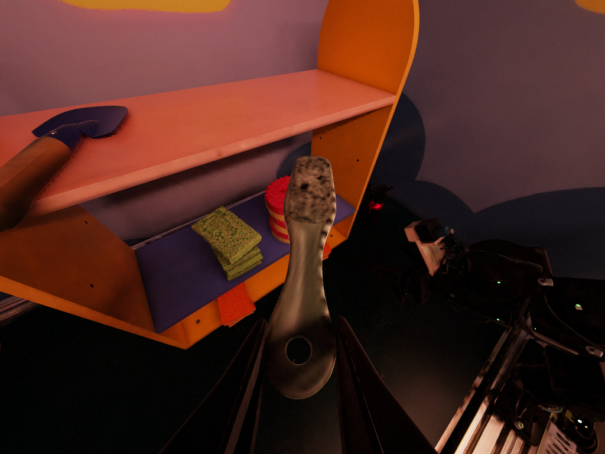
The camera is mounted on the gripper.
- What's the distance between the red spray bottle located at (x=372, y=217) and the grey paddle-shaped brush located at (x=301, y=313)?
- 562 mm
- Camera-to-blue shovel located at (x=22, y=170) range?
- 130 mm
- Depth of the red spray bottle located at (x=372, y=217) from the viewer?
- 607 mm
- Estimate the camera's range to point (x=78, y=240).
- 260 mm
